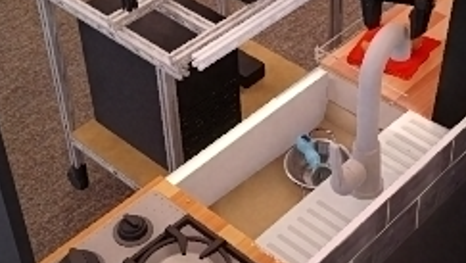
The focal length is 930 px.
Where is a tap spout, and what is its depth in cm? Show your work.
Position in the image: (369, 83)
Endpoints: (356, 140), (399, 23)
Span in pixels = √((399 - 356)² + (140 - 23)²) = 125 px
Real span ≈ 15.4 cm
Distance from the camera = focal length · real span / span in pixels = 930 · 15.4 / 125 = 114.6 cm
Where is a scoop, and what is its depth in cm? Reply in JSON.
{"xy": [313, 160], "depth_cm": 132.3}
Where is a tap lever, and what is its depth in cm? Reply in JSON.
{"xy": [344, 175], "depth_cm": 112.5}
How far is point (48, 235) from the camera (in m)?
1.812
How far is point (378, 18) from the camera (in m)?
1.125
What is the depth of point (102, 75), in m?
1.701
